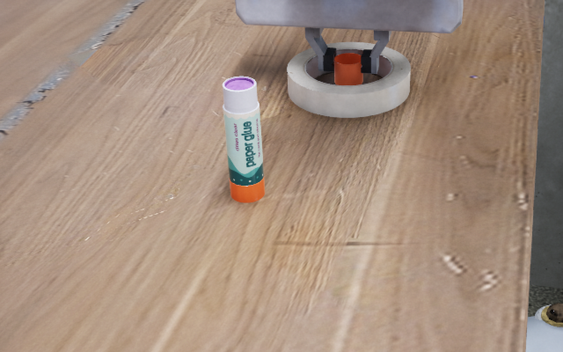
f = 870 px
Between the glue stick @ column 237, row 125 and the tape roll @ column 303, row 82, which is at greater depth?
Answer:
the tape roll
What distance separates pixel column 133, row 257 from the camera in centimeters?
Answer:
roughly 61.2cm
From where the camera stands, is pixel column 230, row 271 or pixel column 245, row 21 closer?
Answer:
pixel column 230, row 271
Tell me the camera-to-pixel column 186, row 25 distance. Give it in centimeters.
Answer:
roughly 97.1cm
